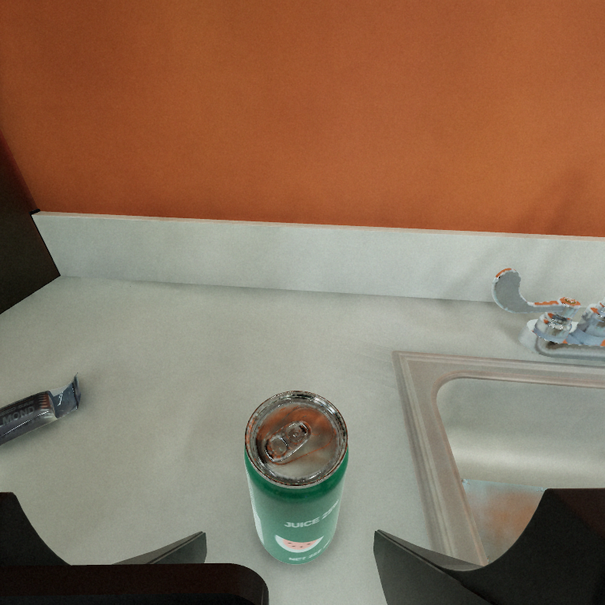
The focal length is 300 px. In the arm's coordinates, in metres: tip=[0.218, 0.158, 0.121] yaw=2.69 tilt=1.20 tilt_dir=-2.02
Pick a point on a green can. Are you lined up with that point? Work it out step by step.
Green can: pixel (298, 472)
Going straight down, the gripper lands at: (291, 595)
Error right in the image ≈ 0.003 m
Error up in the image ≈ 0.023 m
Image right, in the arm's axes = (cos(yaw), sin(yaw)) = (cos(2.69), sin(2.69)) = (-0.900, 0.436)
Image up, in the arm's axes = (-sin(yaw), cos(yaw)) = (-0.436, -0.900)
Move = error right × image right + error up × image up = 0.003 × (-0.900, 0.436) + 0.023 × (-0.436, -0.900) = (-0.013, -0.019) m
Goal = tip + move = (0.218, 0.158) + (-0.013, -0.019) = (0.205, 0.139) m
Distance to move = √((-0.013)² + (-0.019)²) = 0.023 m
Lined up (within 0.02 m)? 0.023 ≥ 0.02, so no
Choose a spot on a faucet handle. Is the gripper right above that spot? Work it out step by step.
Faucet handle: pixel (510, 297)
Going straight down, the gripper lands at: (291, 595)
Error right in the image ≈ 0.228 m
Error up in the image ≈ 0.213 m
Image right, in the arm's axes = (cos(yaw), sin(yaw)) = (cos(2.69), sin(2.69)) = (-0.900, 0.436)
Image up, in the arm's axes = (-sin(yaw), cos(yaw)) = (-0.436, -0.900)
Move = error right × image right + error up × image up = 0.228 × (-0.900, 0.436) + 0.213 × (-0.436, -0.900) = (-0.298, -0.092) m
Goal = tip + move = (0.218, 0.158) + (-0.298, -0.092) = (-0.080, 0.066) m
Distance to move = √((-0.298)² + (-0.092)²) = 0.312 m
Lined up (within 0.02 m)? 0.312 ≥ 0.02, so no
